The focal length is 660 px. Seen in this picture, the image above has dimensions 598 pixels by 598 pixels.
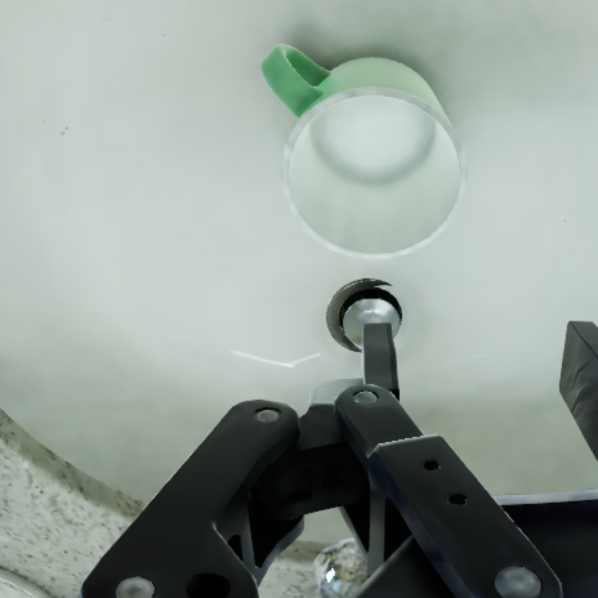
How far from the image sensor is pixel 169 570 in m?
0.083

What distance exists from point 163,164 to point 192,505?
0.286 m

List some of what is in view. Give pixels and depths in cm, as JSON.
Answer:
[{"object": "green cup", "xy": [343, 148], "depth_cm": 34.2}]

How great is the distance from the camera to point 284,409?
4.82 inches

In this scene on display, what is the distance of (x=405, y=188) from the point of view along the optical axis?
32.8 cm

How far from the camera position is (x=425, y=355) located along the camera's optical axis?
0.408 m

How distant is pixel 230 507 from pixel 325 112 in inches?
10.52

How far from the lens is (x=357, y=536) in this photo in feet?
0.394

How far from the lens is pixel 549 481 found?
333mm

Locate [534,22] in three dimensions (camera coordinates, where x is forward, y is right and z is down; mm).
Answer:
(297, 116, -139)

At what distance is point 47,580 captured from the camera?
1.088 feet

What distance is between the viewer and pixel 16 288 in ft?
1.121

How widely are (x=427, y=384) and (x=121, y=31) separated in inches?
10.81

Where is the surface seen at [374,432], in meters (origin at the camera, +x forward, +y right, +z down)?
(0.113, 0.013, 0.023)

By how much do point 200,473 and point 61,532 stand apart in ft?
0.823
